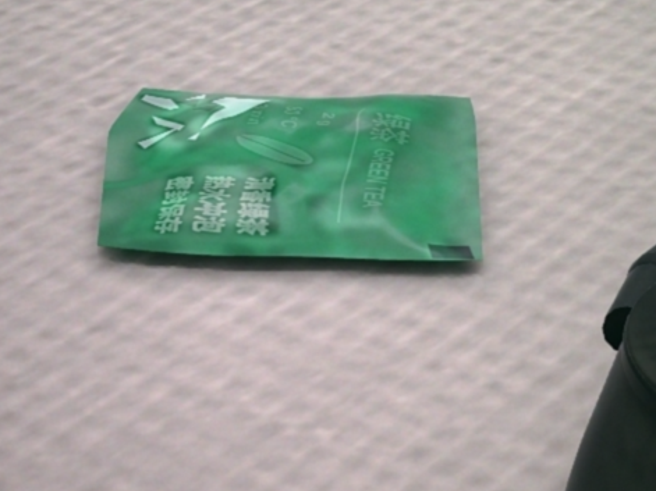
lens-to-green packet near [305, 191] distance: 720 millimeters
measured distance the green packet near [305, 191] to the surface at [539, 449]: 112 millimeters
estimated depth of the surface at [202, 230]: 704 millimeters
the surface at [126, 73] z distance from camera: 795 millimeters
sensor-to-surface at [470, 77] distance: 803 millimeters
